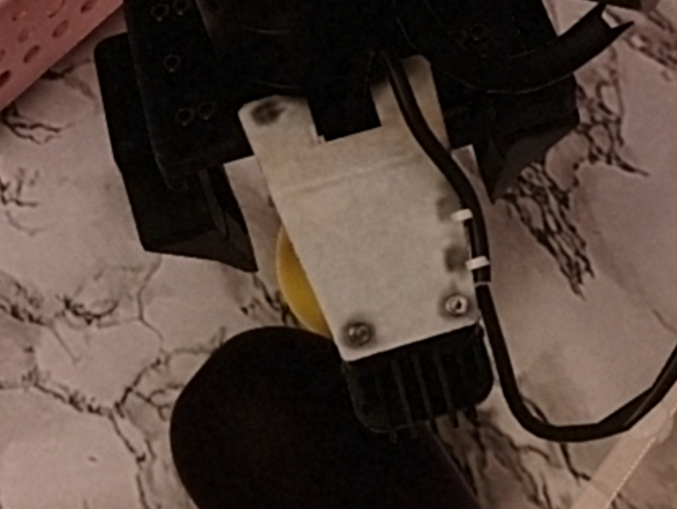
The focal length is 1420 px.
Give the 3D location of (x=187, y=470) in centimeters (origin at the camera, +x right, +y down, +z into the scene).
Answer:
(-4.7, 6.7, 44.8)

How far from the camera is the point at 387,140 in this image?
35.9cm

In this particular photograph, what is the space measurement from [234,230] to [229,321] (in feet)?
0.31

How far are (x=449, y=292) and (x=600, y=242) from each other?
0.656ft

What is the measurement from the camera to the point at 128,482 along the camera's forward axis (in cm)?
49.8

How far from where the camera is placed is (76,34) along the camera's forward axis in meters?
0.56

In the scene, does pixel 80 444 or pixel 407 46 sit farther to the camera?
pixel 80 444

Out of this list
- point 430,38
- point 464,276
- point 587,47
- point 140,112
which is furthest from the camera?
point 140,112

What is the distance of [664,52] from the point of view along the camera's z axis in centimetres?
57.1

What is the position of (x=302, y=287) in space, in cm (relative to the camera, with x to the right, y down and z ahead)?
(-1.2, 1.1, 47.9)

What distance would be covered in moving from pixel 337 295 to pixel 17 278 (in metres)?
0.21

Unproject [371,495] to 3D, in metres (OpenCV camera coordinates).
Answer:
(0.010, 0.073, 0.433)

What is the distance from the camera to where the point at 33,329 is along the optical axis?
0.52 meters

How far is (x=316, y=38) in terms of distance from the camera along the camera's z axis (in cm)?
35.1

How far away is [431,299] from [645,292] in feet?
0.66

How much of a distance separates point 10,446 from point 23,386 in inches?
0.86

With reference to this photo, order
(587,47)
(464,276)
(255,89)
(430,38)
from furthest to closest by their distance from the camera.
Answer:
(255,89)
(464,276)
(430,38)
(587,47)

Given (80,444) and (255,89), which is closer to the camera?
(255,89)

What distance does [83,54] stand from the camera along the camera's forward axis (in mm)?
564

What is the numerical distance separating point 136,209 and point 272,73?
6.5 cm

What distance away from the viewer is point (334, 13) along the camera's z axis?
34.5 centimetres

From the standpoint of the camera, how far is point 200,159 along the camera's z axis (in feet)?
1.23

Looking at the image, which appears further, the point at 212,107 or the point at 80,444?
the point at 80,444
